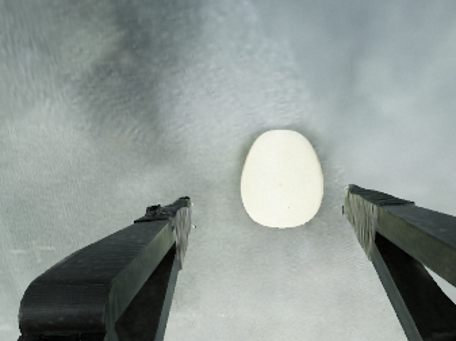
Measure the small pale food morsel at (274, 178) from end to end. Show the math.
Physical span: about 3.6 cm
Edge pixels: (240, 178), (323, 178)
Apparent span = 323 - 240 = 83 px
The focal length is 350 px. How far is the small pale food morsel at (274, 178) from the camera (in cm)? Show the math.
Depth = focal length * physical span / apparent span = 350 * 3.6 / 83 = 15.2 cm
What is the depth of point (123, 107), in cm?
15.7
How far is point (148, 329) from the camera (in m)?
0.11
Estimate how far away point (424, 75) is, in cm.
14.7
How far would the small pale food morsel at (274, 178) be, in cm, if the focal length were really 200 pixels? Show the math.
Depth = focal length * physical span / apparent span = 200 * 3.6 / 83 = 8.7 cm
